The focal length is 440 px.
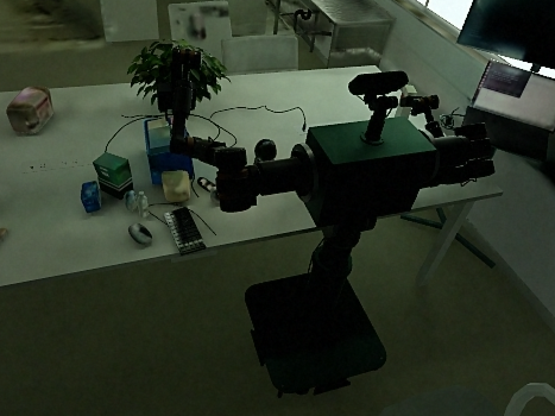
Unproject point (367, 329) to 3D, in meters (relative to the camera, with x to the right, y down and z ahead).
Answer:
(0.385, 0.520, 1.950)

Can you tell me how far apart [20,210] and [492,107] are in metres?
2.073

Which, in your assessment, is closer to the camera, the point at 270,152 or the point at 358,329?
the point at 270,152

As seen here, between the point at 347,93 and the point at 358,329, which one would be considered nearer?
the point at 358,329

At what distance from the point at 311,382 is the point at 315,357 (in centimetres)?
10.4

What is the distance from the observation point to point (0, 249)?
4.708 ft

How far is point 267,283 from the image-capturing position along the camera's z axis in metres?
2.052

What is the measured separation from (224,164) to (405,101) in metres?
1.133

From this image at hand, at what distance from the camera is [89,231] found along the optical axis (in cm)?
153.1

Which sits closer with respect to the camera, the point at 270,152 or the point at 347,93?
the point at 270,152

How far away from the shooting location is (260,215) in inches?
66.09

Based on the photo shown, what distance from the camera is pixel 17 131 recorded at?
184.5 cm

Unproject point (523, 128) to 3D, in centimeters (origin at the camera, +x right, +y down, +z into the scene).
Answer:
(112.0, -36.2, 206.3)

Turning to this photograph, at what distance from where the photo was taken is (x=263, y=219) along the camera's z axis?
1.667 metres

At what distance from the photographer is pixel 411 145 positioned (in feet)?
4.059

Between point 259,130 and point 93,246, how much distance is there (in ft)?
3.092

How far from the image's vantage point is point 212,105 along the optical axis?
7.143 feet
